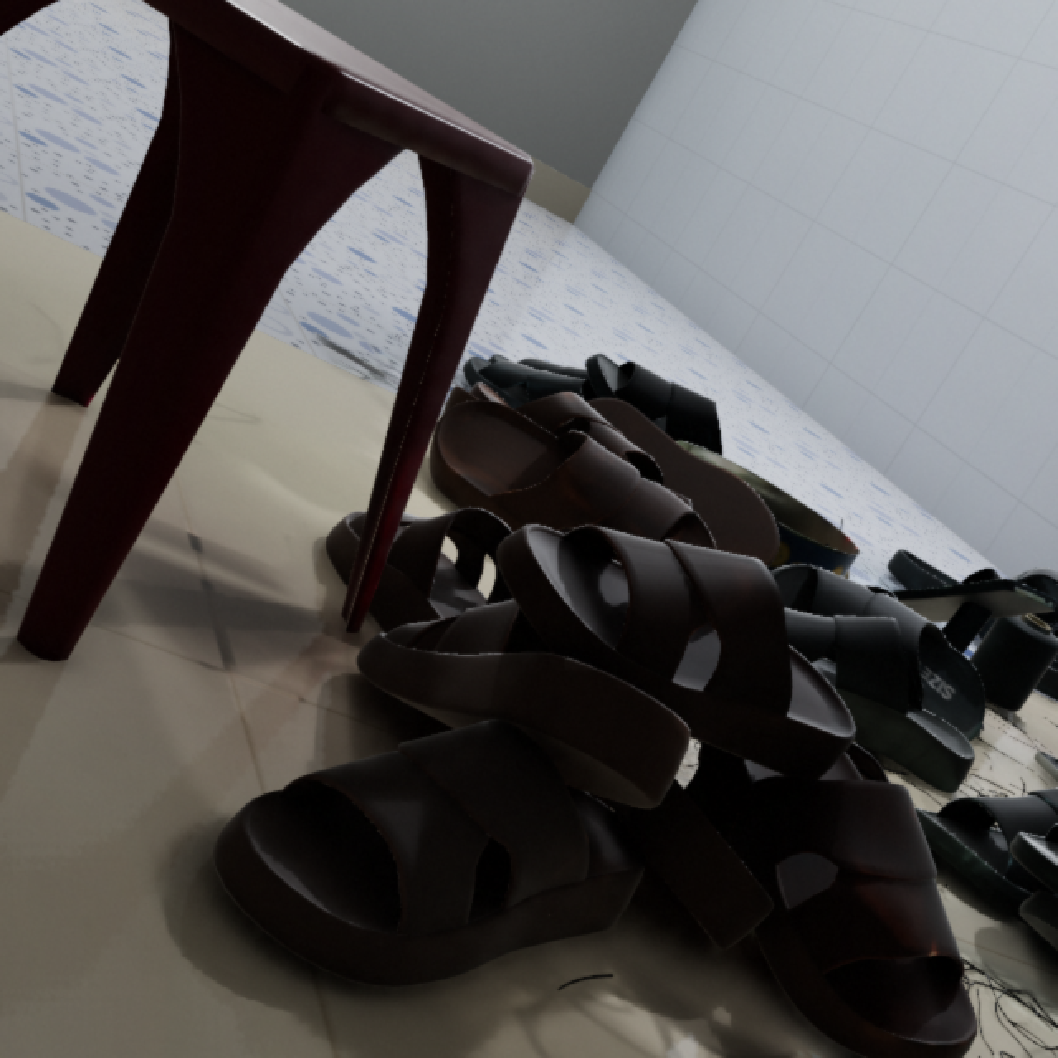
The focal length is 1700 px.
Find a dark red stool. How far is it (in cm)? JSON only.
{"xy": [253, 190], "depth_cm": 77.1}
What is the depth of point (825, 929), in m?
0.850
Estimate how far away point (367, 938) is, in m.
0.666
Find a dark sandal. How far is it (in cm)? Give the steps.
Position in the image: (467, 825)
Endpoints: (395, 750), (464, 973)
Span in the image = √((464 − 395)² + (973 − 750)²) = 233 px
True span ≈ 9.9 cm
Depth = focal length × true span ÷ span in the image = 1700 × 9.9 ÷ 233 = 72.2 cm
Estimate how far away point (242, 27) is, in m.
0.781
